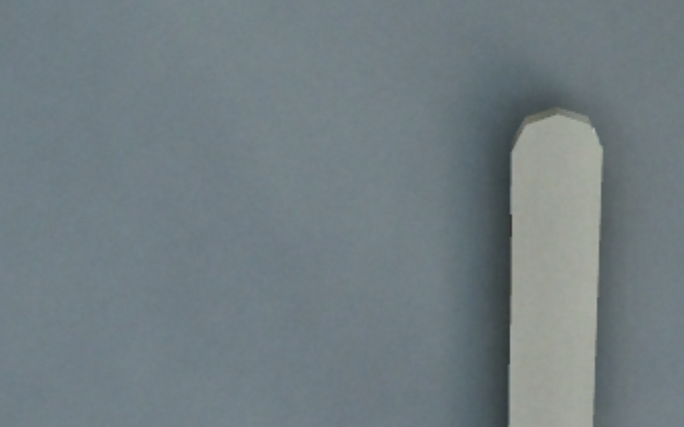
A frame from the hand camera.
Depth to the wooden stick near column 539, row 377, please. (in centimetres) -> I'd say 9.9 centimetres.
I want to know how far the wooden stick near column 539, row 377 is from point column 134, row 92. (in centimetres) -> I get 3.3 centimetres.
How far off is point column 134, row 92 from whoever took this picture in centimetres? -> Looks like 9.5 centimetres.
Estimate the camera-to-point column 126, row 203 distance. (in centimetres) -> Roughly 9.8 centimetres from the viewpoint.
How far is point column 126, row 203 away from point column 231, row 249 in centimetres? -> They're about 0.8 centimetres apart.
